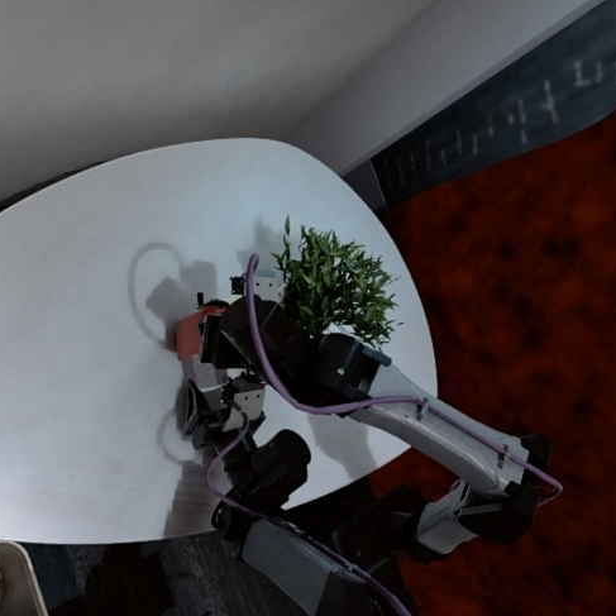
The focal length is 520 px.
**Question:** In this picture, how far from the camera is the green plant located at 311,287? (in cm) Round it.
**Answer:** 76 cm

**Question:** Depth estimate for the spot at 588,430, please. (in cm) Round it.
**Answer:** 100 cm

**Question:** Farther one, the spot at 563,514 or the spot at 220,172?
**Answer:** The spot at 563,514

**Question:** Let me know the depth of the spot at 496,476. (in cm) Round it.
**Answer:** 55 cm

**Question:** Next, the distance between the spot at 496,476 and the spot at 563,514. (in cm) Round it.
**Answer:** 67 cm

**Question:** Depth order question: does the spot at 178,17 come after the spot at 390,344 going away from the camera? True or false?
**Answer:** False

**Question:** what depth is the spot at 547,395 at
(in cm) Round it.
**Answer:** 105 cm

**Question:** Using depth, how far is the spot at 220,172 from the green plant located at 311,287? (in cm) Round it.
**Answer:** 32 cm

